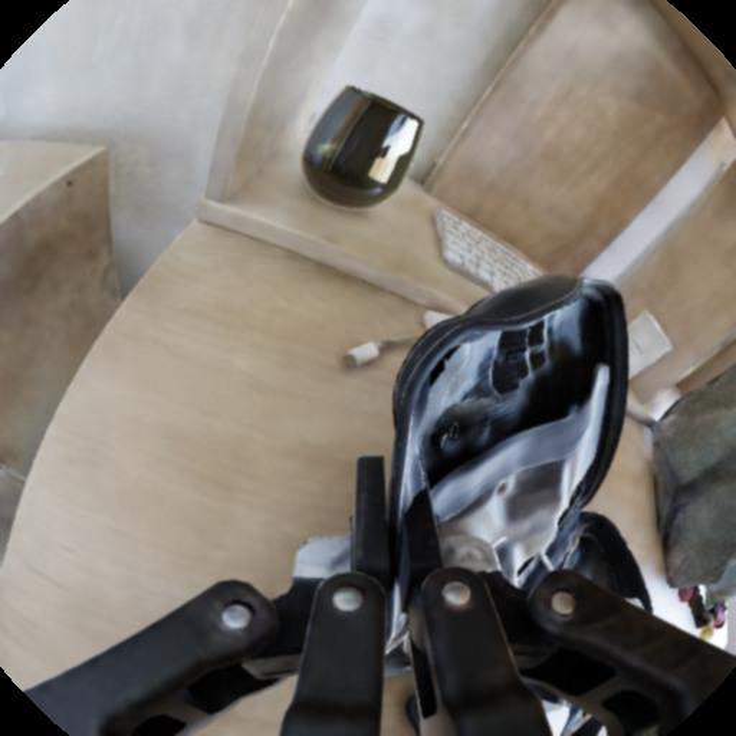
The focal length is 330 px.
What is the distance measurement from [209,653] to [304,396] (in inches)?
5.73

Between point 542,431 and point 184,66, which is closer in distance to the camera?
point 542,431

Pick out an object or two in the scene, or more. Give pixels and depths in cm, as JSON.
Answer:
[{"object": "keyboard", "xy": [505, 272], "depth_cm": 33.6}, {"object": "white adapter", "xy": [367, 348], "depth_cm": 20.3}, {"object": "dark glass container", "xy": [365, 134], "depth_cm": 20.0}]

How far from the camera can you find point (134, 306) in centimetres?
15.3

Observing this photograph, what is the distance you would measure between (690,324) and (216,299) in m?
0.594

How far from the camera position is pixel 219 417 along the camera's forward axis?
0.479 ft

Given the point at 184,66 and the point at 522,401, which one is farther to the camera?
the point at 184,66

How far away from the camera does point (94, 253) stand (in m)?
0.356

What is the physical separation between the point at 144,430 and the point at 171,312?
73mm

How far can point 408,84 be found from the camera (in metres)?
0.316

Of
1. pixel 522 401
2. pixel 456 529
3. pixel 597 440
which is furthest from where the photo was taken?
pixel 597 440

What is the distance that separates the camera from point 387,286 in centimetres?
25.4

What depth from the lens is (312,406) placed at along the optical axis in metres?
0.173

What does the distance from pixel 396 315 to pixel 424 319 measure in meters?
0.026

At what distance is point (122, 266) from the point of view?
1.908ft

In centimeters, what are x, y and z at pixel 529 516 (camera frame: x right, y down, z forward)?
(7.1, 6.5, 12.1)

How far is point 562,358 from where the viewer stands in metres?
0.175

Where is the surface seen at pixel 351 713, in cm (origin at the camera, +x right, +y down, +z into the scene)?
(-0.2, 4.2, 2.4)
